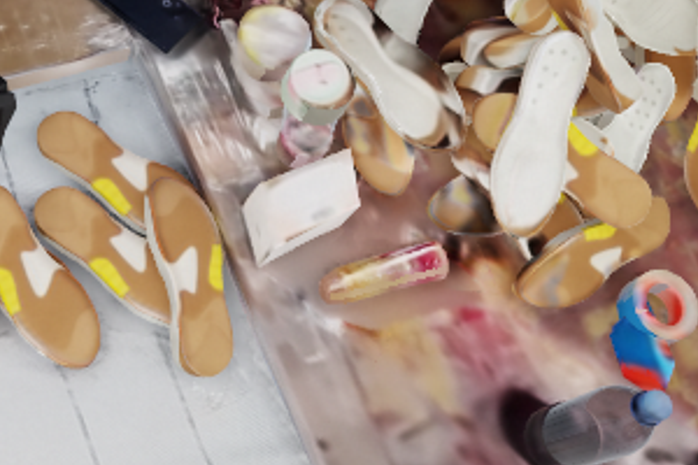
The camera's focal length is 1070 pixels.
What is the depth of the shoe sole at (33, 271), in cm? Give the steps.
True size ≈ 7.8 cm
Edges: (0, 294), (53, 259)
Size in pixels = √((53 - 0)² + (294 - 259)²) = 64 px
Distance = focal length × true size / size in pixels = 1070 × 7.8 / 64 = 130.4 cm
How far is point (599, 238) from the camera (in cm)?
145.0
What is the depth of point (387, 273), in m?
1.382
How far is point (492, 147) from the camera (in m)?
1.416
